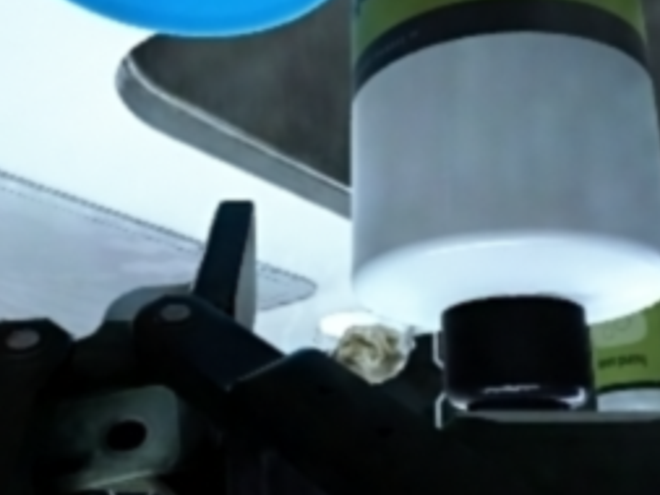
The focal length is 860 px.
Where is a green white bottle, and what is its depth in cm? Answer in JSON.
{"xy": [460, 207], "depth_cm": 14.5}
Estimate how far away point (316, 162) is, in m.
0.604
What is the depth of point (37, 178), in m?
0.563
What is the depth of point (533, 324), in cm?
15.1
